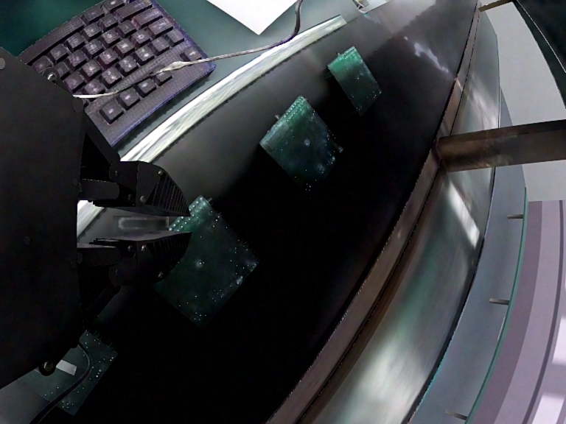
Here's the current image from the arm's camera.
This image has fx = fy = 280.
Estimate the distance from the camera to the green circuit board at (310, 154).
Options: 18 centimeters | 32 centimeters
32 centimeters
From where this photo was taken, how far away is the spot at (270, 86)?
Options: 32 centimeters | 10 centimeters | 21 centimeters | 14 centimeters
32 centimeters
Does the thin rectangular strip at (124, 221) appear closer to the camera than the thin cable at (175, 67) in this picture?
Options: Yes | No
No
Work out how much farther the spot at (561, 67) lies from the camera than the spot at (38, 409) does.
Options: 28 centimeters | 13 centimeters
28 centimeters
